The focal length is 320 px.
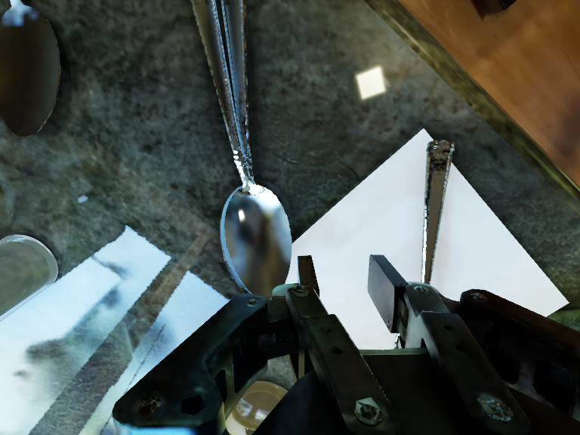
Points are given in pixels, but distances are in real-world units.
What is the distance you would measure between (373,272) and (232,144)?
103 mm

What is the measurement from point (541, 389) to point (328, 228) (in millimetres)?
132

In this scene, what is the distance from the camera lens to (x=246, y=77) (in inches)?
7.07

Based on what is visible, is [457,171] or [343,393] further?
[457,171]

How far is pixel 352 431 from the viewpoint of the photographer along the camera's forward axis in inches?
2.41

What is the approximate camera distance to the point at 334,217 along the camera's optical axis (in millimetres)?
209

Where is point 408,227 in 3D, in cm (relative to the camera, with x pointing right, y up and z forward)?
(7.8, -0.7, 21.2)

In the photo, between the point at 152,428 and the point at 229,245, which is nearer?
the point at 152,428

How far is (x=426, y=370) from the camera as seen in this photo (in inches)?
3.37

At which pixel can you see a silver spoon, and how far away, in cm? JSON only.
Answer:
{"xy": [256, 241], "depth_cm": 20.5}

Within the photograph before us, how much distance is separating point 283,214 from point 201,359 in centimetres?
12.0

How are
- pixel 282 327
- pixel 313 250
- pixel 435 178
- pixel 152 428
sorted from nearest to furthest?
1. pixel 152 428
2. pixel 282 327
3. pixel 435 178
4. pixel 313 250

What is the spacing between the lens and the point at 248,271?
201mm

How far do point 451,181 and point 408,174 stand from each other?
28 millimetres

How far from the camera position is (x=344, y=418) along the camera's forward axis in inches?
2.52

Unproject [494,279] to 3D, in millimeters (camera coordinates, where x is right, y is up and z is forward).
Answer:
(140, -43, 222)

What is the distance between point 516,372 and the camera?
0.109 m

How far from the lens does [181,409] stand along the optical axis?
72mm
